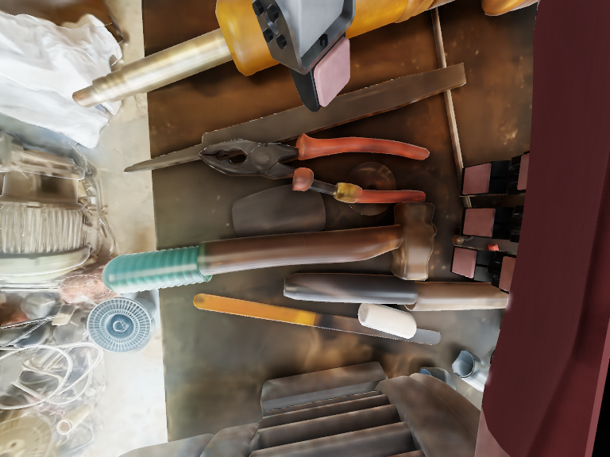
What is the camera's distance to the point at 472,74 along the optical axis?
18.4 centimetres

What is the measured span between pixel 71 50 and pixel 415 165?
1.10 meters

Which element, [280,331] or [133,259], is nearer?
[133,259]

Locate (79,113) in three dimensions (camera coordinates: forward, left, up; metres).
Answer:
(0.730, 0.899, 0.457)

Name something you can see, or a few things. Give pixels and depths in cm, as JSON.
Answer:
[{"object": "red handled pliers", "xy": [256, 155], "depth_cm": 16.1}, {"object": "flat metal file", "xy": [288, 128], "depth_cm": 17.0}, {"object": "hammer", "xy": [366, 244], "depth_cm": 16.2}]

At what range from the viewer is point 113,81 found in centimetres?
14.3

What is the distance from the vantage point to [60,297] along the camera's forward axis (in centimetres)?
82.2

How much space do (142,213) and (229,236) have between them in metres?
0.99

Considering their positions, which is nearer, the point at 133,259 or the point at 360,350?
the point at 133,259

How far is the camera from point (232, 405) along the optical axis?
200mm

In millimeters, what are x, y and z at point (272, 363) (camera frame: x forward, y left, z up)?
(199, 36, -147)

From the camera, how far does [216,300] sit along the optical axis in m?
0.19

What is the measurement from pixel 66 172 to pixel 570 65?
118.5 centimetres

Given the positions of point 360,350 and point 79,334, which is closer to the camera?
point 360,350

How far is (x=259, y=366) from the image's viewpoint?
0.20 metres

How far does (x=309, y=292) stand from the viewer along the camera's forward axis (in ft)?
0.55

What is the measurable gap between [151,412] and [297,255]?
1.50 meters

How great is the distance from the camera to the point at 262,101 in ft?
0.57
